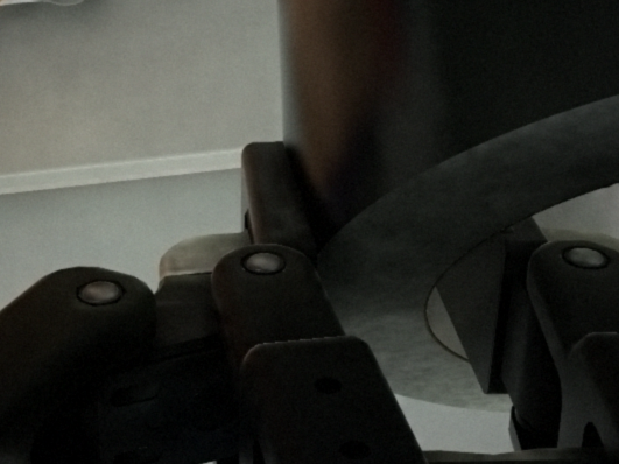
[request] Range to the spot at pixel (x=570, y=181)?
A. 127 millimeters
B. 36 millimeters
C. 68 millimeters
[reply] A. 127 millimeters
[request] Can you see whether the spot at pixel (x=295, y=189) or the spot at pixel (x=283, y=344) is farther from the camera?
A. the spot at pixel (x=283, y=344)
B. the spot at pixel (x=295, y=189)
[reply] B. the spot at pixel (x=295, y=189)
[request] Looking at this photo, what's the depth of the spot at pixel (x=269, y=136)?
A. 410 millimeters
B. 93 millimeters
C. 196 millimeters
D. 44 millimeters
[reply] A. 410 millimeters
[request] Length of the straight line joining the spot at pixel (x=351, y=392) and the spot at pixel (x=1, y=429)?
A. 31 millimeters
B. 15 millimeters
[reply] A. 31 millimeters
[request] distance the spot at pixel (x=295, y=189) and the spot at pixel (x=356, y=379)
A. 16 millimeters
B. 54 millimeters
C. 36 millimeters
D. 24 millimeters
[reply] B. 54 millimeters
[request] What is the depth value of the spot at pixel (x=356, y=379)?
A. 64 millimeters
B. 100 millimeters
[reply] B. 100 millimeters
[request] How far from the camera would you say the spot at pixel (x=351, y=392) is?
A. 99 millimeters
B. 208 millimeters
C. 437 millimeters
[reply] A. 99 millimeters
